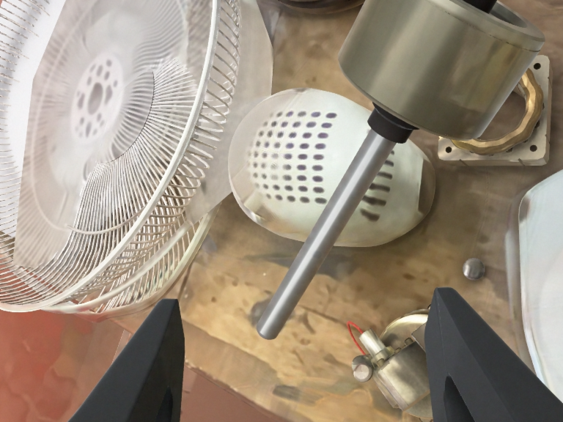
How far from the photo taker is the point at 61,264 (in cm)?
59.6

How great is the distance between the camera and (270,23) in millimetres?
566

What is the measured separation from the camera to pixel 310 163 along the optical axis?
369 millimetres

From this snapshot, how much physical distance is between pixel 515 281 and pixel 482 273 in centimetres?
2.3

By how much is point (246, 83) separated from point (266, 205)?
0.453 feet

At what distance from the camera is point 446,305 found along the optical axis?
0.10 meters

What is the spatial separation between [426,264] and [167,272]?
252mm

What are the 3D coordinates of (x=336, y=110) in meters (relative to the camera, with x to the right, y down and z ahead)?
(0.034, -0.061, 0.374)

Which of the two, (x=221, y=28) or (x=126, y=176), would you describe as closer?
(x=221, y=28)

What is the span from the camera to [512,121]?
45.4 centimetres

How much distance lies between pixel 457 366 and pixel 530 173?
1.267 feet

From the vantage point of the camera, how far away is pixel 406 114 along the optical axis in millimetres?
141

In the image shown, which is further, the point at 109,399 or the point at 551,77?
the point at 551,77

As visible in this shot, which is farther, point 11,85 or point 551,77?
point 11,85

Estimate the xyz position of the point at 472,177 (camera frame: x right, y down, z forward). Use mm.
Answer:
(144, -25, 464)

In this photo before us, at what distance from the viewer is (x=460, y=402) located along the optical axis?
0.10 m

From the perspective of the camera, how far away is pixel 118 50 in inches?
23.26
